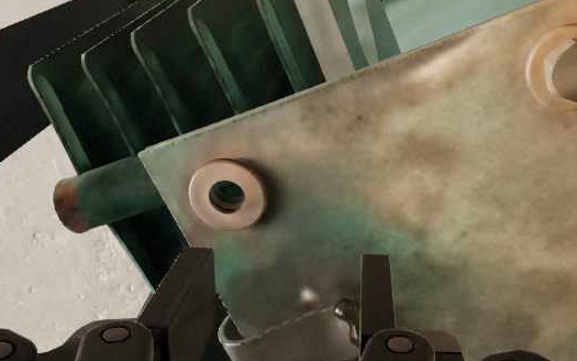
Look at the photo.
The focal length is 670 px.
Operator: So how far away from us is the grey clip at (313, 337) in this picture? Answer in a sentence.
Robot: The grey clip at (313, 337) sits about 219 millimeters away.
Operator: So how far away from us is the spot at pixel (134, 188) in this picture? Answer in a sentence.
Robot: The spot at pixel (134, 188) sits about 543 millimeters away.
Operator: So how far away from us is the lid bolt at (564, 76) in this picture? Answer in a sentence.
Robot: The lid bolt at (564, 76) sits about 168 millimeters away.
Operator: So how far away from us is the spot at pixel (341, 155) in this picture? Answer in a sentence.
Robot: The spot at pixel (341, 155) sits about 194 millimeters away.
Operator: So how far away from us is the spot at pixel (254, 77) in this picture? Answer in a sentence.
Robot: The spot at pixel (254, 77) sits about 577 millimeters away.
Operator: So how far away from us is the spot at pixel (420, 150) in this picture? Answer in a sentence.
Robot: The spot at pixel (420, 150) sits about 190 millimeters away.
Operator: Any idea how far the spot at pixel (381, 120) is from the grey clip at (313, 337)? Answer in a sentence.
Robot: They're about 77 millimeters apart.
